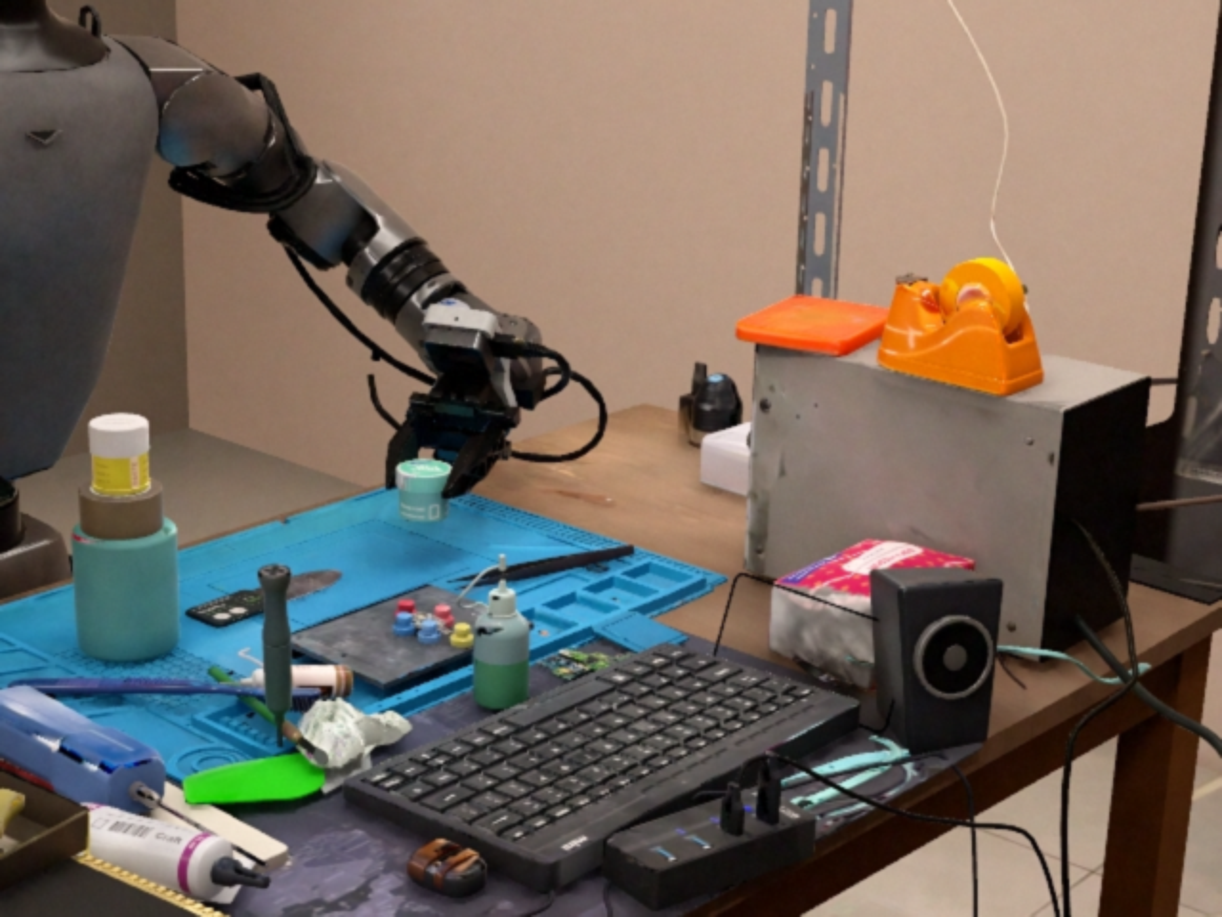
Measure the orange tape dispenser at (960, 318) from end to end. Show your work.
Physical size: about 9.1 cm
Edges: (891, 302), (1034, 336)
Size in the image = sqrt((1034 - 891)^2 + (336 - 302)^2) = 147 px
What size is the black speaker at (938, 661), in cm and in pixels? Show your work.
Physical size: about 10.5 cm
Edges: (936, 567), (940, 750)
Size in the image = sqrt((940 - 936)^2 + (750 - 567)^2) = 183 px
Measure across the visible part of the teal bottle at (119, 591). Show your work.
Physical size: about 6.1 cm
Edges: (74, 593), (179, 589)
Size in the image = sqrt((179 - 74)^2 + (593 - 589)^2) = 105 px
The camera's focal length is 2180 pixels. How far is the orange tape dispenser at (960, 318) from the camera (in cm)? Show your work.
Depth = focal length * physical size / size in the image = 2180 * 9.1 / 147 = 135.0 cm
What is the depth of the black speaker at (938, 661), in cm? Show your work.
Depth = focal length * physical size / size in the image = 2180 * 10.5 / 183 = 125.1 cm
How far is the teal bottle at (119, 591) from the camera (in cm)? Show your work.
Depth = focal length * physical size / size in the image = 2180 * 6.1 / 105 = 126.6 cm
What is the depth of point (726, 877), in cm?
106.7
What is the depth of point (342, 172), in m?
1.614
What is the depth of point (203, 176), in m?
1.586
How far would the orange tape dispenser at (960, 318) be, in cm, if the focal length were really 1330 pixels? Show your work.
Depth = focal length * physical size / size in the image = 1330 * 9.1 / 147 = 82.3 cm
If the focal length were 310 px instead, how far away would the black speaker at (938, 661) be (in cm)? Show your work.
Depth = focal length * physical size / size in the image = 310 * 10.5 / 183 = 17.8 cm
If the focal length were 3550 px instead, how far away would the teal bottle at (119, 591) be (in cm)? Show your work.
Depth = focal length * physical size / size in the image = 3550 * 6.1 / 105 = 206.2 cm
